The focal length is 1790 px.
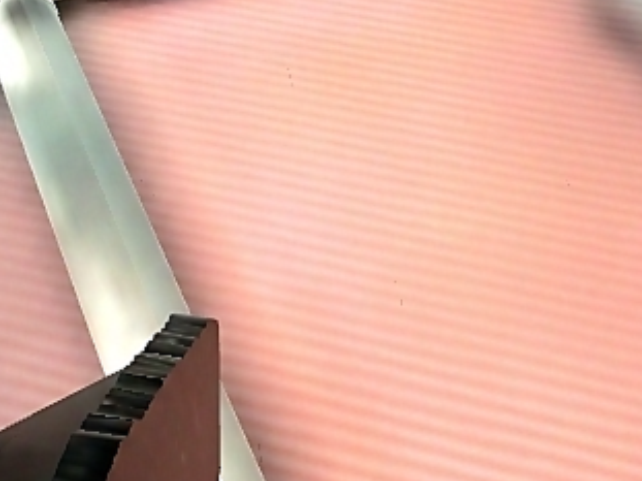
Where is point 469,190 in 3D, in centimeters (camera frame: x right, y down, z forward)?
(3.7, -1.2, 44.9)

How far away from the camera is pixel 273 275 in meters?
0.425

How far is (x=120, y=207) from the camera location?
0.413 m

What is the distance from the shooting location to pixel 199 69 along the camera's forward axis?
1.689ft

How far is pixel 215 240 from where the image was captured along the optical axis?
1.443ft

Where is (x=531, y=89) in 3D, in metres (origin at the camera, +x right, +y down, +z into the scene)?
(0.058, -0.041, 0.489)

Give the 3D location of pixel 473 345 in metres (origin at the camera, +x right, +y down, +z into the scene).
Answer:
(0.034, 0.023, 0.395)

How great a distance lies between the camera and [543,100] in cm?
48.4

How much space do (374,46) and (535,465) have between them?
7.47 inches

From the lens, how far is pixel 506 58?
0.505 m

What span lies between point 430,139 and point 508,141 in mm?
21

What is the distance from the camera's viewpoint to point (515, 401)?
37.8cm

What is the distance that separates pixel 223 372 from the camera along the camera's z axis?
1.297ft

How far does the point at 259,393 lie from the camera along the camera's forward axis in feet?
1.274
